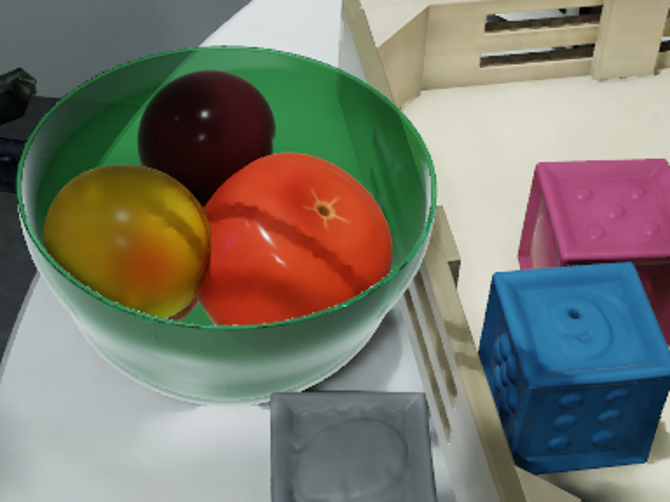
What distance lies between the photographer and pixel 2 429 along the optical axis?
587 mm

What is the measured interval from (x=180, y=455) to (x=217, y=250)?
0.269ft

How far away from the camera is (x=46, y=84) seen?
181.8cm

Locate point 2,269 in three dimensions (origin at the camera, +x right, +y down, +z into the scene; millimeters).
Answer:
(-353, 19, 1646)

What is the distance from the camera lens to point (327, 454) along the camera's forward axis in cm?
51.7

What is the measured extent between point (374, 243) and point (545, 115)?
0.184m

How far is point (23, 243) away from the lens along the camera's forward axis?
1.674 meters

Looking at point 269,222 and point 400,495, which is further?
point 269,222

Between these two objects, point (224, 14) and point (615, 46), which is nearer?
point (615, 46)

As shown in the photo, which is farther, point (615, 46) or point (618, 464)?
point (615, 46)

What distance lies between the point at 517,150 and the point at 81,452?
24.7 centimetres

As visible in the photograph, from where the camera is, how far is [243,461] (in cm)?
58.1

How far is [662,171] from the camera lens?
61.7 centimetres

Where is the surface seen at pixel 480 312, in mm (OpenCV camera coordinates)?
(59, 25, 632)

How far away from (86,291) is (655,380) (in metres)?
0.201

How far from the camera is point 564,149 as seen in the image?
70.5cm

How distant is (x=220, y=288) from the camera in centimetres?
56.0

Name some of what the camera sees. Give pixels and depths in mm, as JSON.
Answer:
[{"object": "blue cube", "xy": [573, 373], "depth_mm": 541}]
